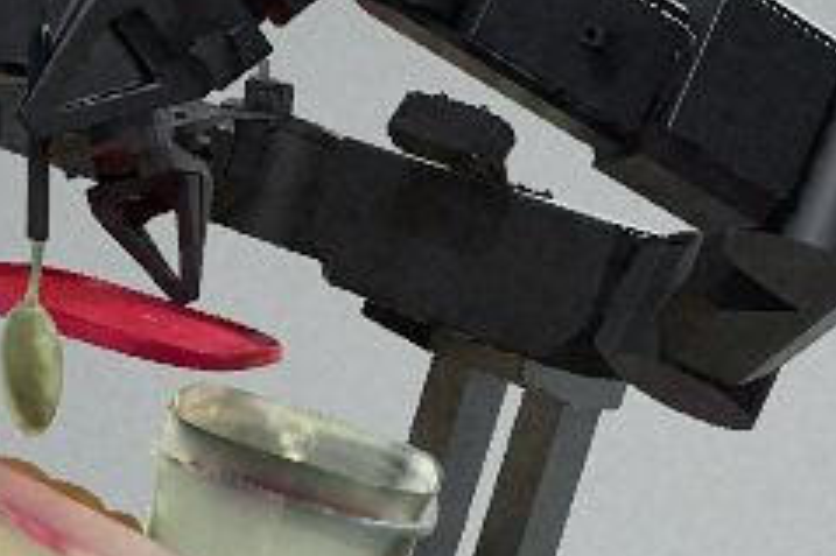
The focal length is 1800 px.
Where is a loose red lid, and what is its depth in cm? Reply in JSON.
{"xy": [180, 330], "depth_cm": 105.8}
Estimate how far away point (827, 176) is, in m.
0.92
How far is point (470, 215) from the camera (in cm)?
136.1
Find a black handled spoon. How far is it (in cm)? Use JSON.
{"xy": [33, 354], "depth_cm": 81.8}
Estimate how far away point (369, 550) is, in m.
1.03
